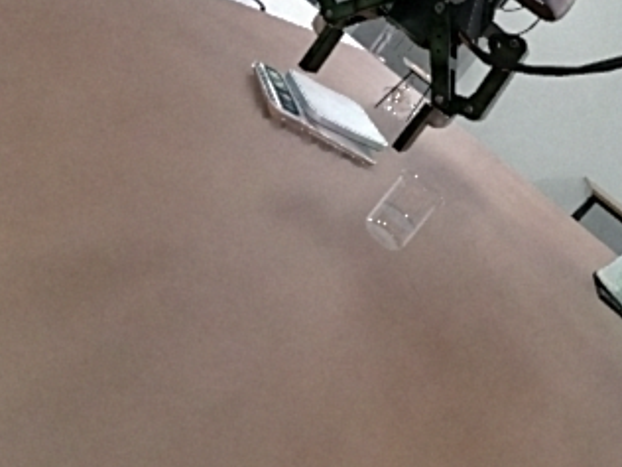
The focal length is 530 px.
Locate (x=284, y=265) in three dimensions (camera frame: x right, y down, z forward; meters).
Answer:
(-0.017, 0.017, 0.429)

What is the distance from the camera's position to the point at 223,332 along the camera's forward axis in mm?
337

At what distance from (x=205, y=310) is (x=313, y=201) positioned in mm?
232

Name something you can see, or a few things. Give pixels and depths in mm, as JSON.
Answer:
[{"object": "beaker", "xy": [412, 211], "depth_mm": 543}, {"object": "digital balance", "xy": [286, 93], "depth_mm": 701}]

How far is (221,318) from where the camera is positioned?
345 millimetres

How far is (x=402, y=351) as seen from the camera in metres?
0.44

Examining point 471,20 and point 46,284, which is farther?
point 46,284

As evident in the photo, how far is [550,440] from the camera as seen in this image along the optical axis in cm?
47.9

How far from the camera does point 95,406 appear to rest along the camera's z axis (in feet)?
0.85

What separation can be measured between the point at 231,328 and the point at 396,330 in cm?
16.8

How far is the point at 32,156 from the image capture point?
13.61 inches

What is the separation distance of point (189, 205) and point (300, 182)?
0.18 metres

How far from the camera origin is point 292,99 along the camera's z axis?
698 mm

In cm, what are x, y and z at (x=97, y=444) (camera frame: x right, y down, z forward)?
(-8.3, 7.8, 24.9)

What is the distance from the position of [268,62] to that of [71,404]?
0.71 m

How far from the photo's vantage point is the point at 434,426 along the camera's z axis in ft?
1.29
